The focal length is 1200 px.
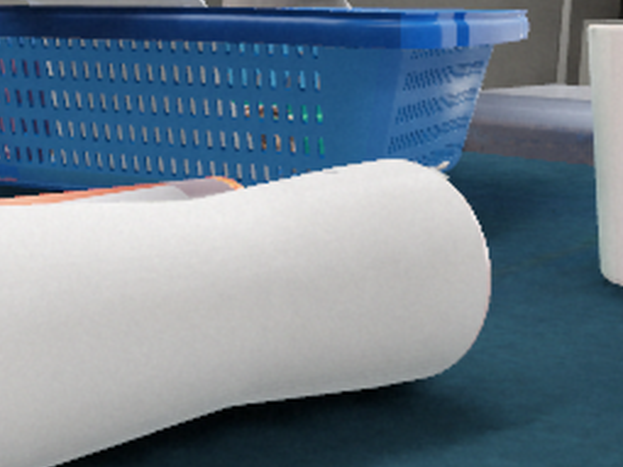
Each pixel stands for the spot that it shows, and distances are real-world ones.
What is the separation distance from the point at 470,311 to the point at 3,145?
409 millimetres

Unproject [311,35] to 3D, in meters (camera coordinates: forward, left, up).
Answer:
(0.554, 0.001, 0.091)

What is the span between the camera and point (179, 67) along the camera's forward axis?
60.4cm

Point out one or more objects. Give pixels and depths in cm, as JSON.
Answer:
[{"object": "blue basket", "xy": [382, 55], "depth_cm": 57.2}, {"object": "white bottle", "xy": [101, 306], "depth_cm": 24.7}]

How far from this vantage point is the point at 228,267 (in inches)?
10.86

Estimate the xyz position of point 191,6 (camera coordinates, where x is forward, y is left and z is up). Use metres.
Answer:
(0.589, 0.059, 0.112)

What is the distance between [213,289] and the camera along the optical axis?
27.0cm

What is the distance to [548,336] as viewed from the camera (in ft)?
1.356

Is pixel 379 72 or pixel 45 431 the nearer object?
pixel 45 431

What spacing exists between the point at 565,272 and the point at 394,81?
0.131 meters

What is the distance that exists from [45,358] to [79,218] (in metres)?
0.038

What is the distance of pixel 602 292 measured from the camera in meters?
0.480

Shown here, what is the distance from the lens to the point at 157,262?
0.262 meters

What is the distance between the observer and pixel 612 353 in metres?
0.396

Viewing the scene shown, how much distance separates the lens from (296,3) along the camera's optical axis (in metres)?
1.126

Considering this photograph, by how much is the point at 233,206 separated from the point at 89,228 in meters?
0.047
